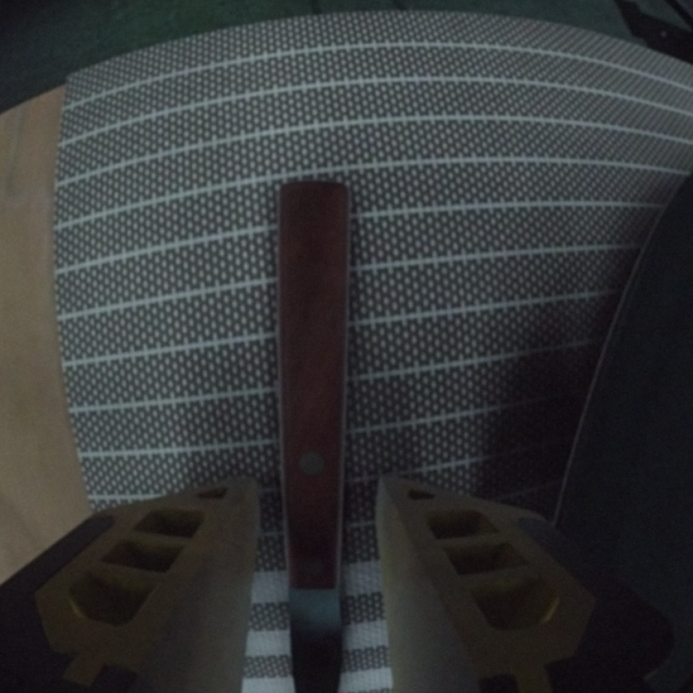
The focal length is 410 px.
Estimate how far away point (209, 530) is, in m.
0.061
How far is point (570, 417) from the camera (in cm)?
9.8
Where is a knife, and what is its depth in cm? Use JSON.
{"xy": [320, 453], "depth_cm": 8.7}
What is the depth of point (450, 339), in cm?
9.6
